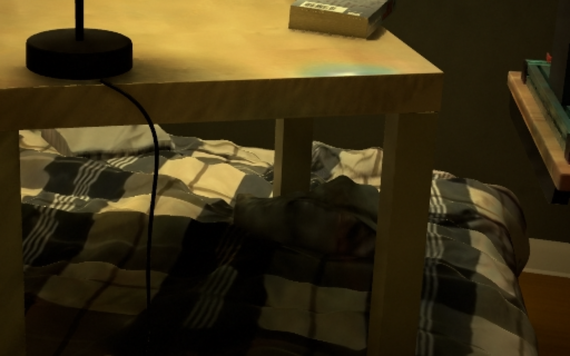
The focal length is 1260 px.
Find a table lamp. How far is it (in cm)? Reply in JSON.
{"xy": [110, 56], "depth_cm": 140.8}
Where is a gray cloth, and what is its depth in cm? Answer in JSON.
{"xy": [303, 220], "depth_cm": 194.7}
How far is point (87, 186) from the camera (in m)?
2.168
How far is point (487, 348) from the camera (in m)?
1.792
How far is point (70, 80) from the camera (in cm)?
140.3
